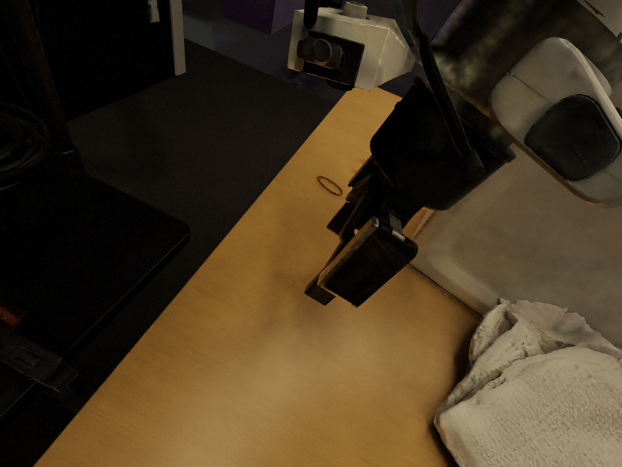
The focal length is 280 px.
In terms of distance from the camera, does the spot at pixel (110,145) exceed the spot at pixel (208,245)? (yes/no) yes
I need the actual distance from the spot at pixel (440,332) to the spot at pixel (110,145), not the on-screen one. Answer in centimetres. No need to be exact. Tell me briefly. Around 175 centimeters.
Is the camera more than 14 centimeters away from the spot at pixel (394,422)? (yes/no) yes
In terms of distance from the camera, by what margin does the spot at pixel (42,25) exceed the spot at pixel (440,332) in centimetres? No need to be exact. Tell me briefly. About 88 centimeters.
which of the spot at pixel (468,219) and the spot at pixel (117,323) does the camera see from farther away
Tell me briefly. I think the spot at pixel (117,323).
